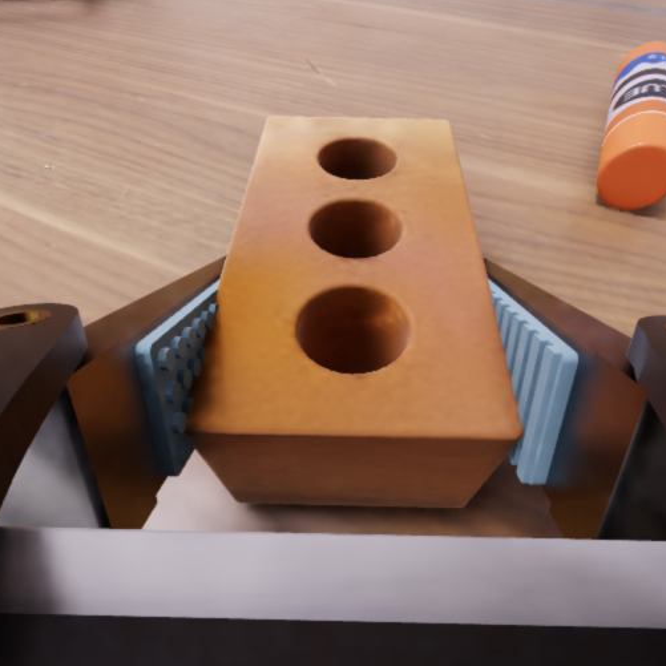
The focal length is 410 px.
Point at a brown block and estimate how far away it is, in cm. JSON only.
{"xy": [384, 340], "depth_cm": 9.0}
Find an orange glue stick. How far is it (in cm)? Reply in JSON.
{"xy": [646, 69], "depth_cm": 17.8}
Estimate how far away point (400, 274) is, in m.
0.082
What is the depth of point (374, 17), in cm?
28.6
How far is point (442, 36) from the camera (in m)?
0.267
